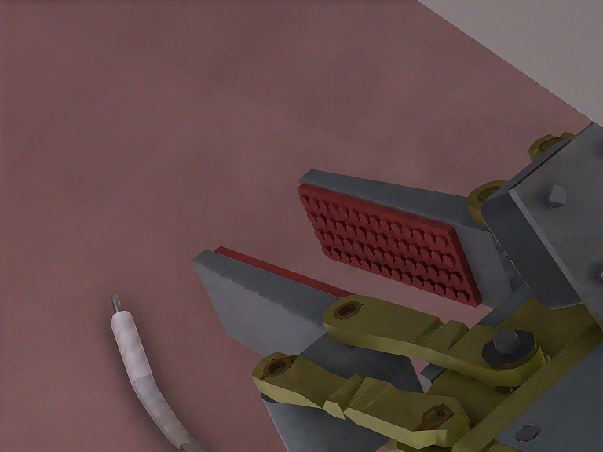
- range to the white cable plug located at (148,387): 461 millimetres
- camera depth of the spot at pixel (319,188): 415 millimetres
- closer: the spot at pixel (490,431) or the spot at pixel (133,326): the spot at pixel (490,431)
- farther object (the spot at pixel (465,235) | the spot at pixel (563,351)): the spot at pixel (465,235)
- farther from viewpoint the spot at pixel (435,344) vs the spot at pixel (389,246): the spot at pixel (389,246)
